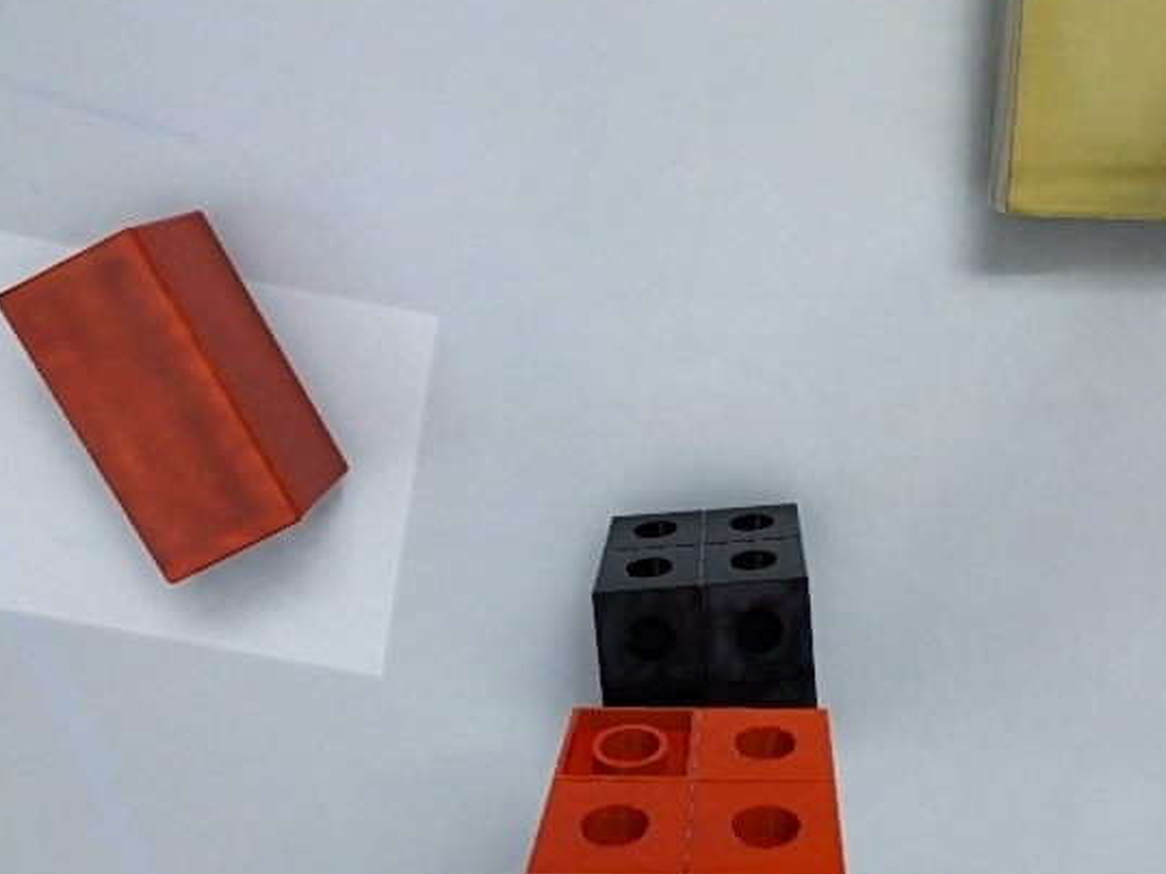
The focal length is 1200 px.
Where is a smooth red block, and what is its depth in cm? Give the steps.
Location: (150, 348)
Opposite edges: (92, 245), (261, 539)
Span in the image = √((261 − 92)² + (539 − 245)²) = 339 px
Actual span ≈ 6.0 cm
Depth = focal length × actual span / span in the image = 1200 × 6.0 / 339 = 21.2 cm
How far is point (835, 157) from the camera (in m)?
0.237
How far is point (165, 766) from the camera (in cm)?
25.8
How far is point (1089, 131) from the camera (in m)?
0.217
